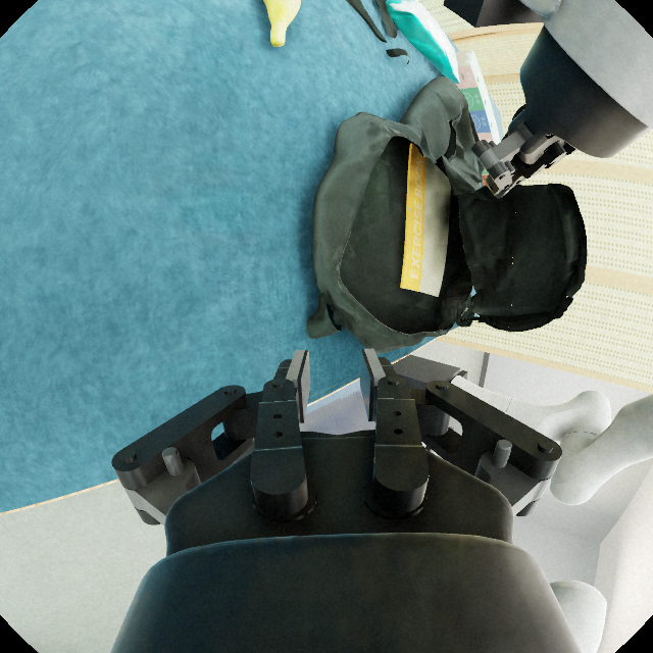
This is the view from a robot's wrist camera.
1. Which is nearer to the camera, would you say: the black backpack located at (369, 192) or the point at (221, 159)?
The point at (221, 159)
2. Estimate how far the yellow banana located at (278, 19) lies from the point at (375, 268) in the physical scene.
About 290 mm
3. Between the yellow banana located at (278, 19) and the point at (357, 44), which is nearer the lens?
The yellow banana located at (278, 19)
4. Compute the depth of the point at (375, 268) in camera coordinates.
About 343 mm
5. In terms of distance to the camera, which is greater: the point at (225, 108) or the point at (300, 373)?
The point at (225, 108)
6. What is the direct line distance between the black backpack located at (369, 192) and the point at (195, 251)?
About 207 mm
